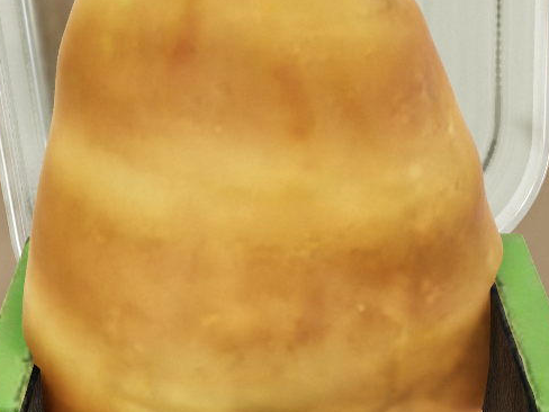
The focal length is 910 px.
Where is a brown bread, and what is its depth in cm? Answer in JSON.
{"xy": [316, 305], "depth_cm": 11.2}
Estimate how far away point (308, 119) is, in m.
0.104
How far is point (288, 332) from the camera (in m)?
0.112
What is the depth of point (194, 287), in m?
0.109
